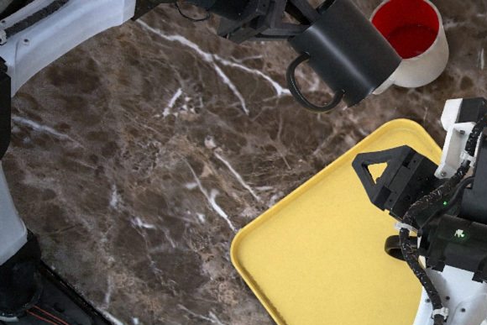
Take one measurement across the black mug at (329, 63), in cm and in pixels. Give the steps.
True size ≈ 11.6 cm
Endpoints: (293, 95), (373, 25)
Apparent size = √((373 - 293)² + (95 - 25)²) = 106 px
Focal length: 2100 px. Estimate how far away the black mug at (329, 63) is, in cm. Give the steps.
Depth = focal length × true size / apparent size = 2100 × 11.6 / 106 = 229.8 cm
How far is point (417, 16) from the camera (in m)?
2.44
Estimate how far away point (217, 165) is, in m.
2.45
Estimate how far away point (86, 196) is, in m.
2.46
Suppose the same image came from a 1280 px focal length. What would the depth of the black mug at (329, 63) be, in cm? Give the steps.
Depth = focal length × true size / apparent size = 1280 × 11.6 / 106 = 140.1 cm
